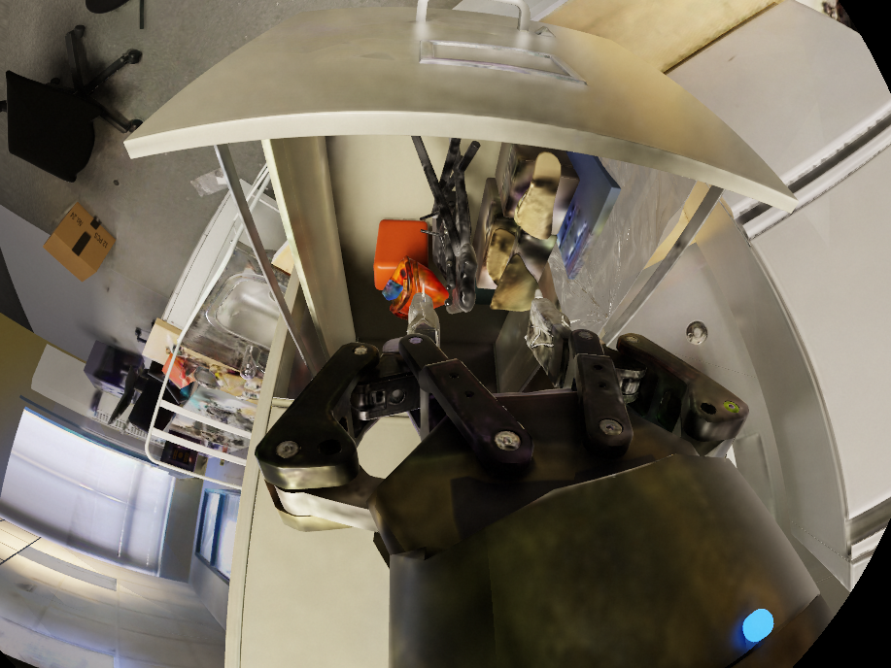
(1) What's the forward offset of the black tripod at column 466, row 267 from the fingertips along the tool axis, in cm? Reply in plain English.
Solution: Ignoring sideways offset, the black tripod at column 466, row 267 is ahead of the fingertips along the gripper's axis by 12.4 cm.
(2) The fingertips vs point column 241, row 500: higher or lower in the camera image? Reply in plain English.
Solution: The fingertips are higher in the camera image.
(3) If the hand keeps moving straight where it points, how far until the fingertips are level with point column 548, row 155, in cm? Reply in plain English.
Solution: The gripper's remaining advance to be level with point column 548, row 155 is 17.6 cm.
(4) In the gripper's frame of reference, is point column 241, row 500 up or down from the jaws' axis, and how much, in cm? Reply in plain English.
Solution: The up/down move of the end effector in its own frame that lines it up with point column 241, row 500 is 19.7 cm down.
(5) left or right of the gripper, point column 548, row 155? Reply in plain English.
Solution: Aligning the TCP with point column 548, row 155 requires a shift to the right.
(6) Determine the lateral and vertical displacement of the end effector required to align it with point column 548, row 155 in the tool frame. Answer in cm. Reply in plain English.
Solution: The sideways and vertical offset from the gripper's axis to point column 548, row 155 is 9.7 cm right and 8.6 cm up.
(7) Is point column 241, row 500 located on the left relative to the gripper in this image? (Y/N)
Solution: Y
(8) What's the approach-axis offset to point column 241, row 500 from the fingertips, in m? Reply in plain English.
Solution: Only counting the approach direction, point column 241, row 500 is forward of the fingertip plane by 0.033 m.
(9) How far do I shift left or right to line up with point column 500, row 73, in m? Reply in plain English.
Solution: The arm's lateral step to align the jaws with point column 500, row 73 is 0.011 m right.
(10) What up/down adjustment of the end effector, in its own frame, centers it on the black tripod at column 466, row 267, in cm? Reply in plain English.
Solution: The gripper's vertical error to the black tripod at column 466, row 267, expressed in its own frame, is 1.0 cm down.
